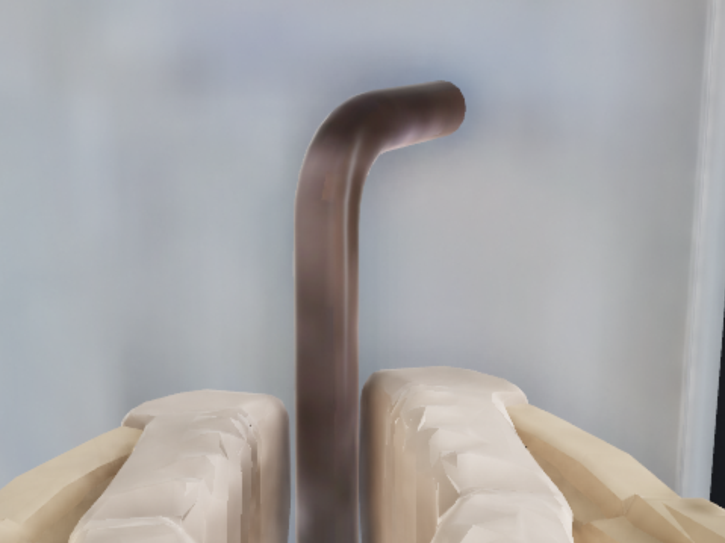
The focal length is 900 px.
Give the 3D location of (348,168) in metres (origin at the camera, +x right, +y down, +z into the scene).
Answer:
(-0.001, -0.011, 0.094)

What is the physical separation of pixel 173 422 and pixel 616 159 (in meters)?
0.059

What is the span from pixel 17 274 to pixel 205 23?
66mm

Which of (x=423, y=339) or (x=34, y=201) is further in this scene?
(x=34, y=201)

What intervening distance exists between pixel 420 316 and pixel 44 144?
0.262 ft

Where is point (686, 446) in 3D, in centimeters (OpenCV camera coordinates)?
(3.8, 2.1, 10.8)

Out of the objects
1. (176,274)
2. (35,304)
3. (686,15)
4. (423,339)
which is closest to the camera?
(686,15)

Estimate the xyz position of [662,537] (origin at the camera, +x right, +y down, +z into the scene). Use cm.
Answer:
(2.0, 1.8, 6.1)

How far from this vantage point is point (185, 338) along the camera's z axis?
14.9 cm

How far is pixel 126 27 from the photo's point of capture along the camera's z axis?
145 mm

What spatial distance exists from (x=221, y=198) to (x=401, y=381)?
0.059m

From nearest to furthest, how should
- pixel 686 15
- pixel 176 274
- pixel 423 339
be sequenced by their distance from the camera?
pixel 686 15, pixel 423 339, pixel 176 274

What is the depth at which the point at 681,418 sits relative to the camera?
0.350 ft

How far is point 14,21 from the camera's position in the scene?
159mm

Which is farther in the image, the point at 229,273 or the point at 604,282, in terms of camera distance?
the point at 229,273

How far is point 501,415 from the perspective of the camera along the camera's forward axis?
77mm

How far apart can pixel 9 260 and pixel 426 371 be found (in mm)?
106

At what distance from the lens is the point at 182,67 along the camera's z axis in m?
0.140

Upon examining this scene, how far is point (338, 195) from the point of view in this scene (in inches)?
3.68

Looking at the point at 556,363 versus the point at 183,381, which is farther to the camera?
the point at 183,381

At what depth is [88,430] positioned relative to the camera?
16.6 cm

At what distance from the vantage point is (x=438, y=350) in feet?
0.403

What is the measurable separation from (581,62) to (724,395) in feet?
1.609
